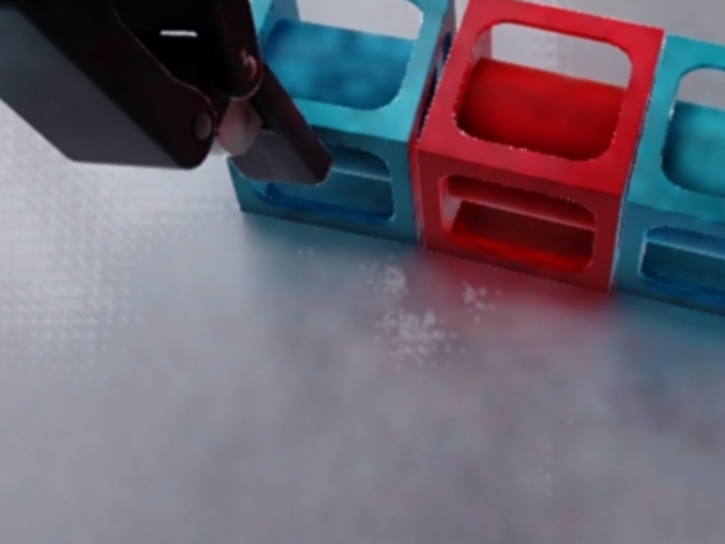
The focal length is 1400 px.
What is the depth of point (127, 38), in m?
0.227
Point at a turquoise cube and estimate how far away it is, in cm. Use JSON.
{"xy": [706, 192], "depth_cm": 30.0}
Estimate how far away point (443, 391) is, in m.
0.315
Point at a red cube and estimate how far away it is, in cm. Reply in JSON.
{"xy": [586, 145], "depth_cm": 30.5}
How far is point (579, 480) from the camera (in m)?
0.303
